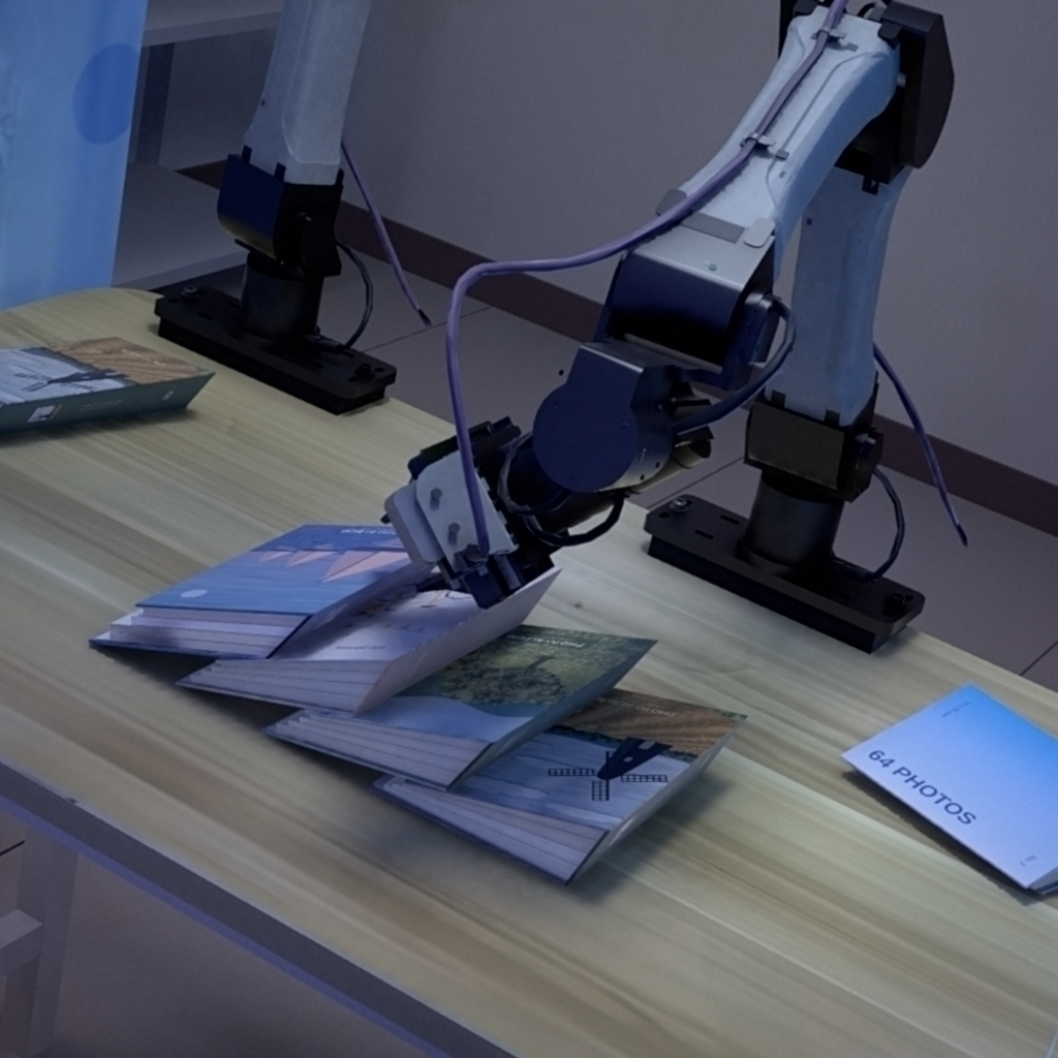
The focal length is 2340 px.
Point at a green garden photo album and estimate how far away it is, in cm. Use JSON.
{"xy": [427, 735], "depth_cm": 128.6}
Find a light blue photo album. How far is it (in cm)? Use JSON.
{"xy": [1013, 808], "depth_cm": 140.1}
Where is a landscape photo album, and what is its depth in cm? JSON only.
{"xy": [52, 402], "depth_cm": 162.9}
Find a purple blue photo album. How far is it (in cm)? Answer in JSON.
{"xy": [238, 616], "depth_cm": 134.2}
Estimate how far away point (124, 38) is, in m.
1.892
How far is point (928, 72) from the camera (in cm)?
135.2
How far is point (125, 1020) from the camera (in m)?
2.259
